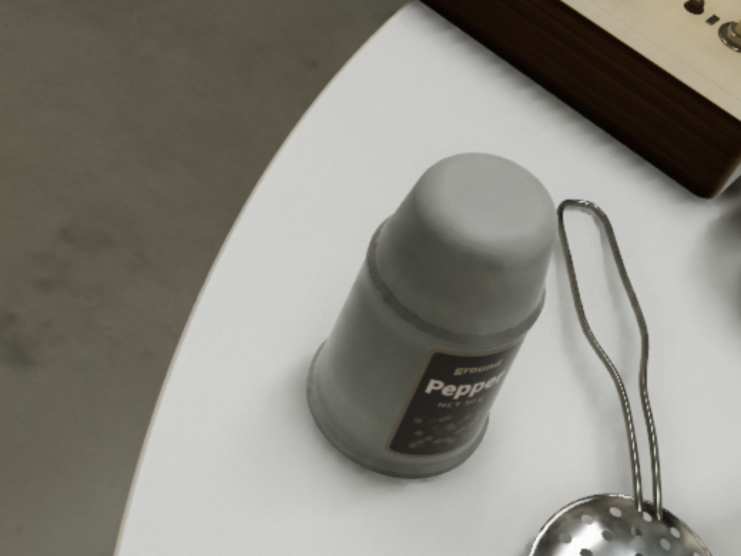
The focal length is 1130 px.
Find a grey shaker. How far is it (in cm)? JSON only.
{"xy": [473, 241], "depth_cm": 21.1}
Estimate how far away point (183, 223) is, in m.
1.284
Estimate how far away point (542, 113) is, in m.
0.346
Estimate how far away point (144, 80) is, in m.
1.408
